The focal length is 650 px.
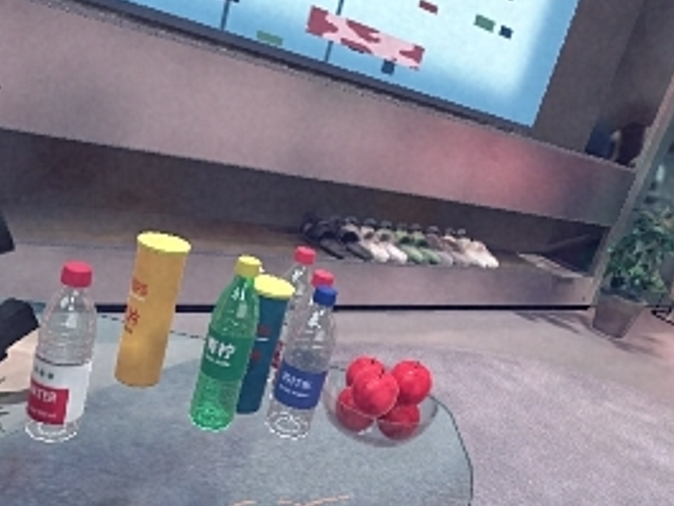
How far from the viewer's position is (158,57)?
71.81 inches

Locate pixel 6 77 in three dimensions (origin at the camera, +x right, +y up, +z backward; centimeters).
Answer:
(-78.9, 41.7, -164.3)

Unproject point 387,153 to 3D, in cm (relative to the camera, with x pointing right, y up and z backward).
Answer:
(19.1, 36.1, -240.5)

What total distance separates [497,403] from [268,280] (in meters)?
1.44

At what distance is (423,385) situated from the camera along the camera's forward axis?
0.95m

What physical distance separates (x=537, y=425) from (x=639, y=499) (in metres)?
0.38

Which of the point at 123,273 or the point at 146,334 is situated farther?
the point at 123,273

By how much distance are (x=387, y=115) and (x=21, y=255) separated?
4.130ft

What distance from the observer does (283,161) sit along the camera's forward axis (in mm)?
2167

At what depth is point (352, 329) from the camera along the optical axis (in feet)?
8.01

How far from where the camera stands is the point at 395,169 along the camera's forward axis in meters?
2.46

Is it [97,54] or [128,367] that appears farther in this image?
[97,54]

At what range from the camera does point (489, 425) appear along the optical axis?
1.97 metres

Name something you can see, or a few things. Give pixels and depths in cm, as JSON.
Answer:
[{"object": "yellow lidded chip can", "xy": [141, 341], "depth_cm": 94.0}, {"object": "red fruit", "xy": [372, 390], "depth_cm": 90.2}, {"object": "red capped water bottle", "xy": [69, 354], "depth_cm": 76.0}, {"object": "green soda bottle", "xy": [217, 408], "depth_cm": 88.7}, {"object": "clear fruit bowl", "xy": [367, 433], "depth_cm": 91.8}]

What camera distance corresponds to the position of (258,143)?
2.09 metres

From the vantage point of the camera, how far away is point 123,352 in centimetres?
95.2

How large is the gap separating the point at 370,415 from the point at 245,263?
0.28 meters

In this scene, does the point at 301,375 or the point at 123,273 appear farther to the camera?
the point at 123,273
